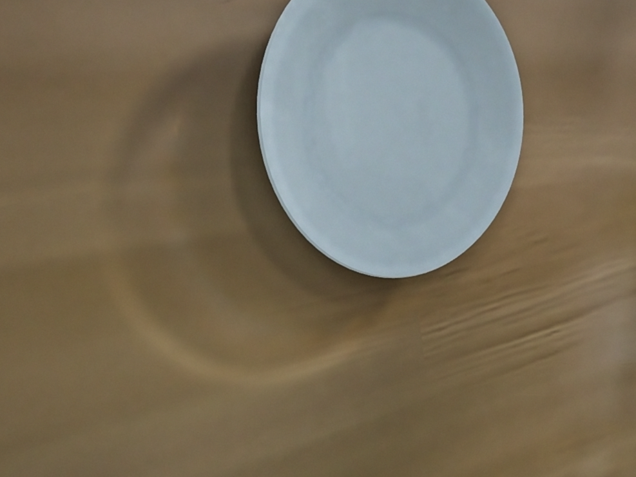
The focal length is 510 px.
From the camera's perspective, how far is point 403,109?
0.851ft

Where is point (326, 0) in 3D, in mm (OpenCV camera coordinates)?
(4, -103, 225)

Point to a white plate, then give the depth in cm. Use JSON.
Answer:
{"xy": [387, 55], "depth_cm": 25.1}

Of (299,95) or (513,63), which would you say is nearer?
(299,95)

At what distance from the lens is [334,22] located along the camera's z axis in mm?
233

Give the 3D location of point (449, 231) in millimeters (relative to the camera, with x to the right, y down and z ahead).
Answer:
(71, -4, 274)

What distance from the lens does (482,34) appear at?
0.868 ft

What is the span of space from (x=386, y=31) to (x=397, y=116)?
0.132 ft

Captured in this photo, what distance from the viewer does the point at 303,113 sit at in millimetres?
235

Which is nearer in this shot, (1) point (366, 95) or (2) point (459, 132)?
(1) point (366, 95)

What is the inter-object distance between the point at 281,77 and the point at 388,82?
0.06 meters

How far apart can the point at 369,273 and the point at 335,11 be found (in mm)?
121

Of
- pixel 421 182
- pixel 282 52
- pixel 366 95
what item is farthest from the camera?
pixel 421 182

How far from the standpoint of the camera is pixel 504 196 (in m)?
0.28

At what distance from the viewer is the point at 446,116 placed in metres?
0.27

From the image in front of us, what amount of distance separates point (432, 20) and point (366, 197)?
9.3cm

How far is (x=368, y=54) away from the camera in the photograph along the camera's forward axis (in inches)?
9.70

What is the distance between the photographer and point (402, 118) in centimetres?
26.0
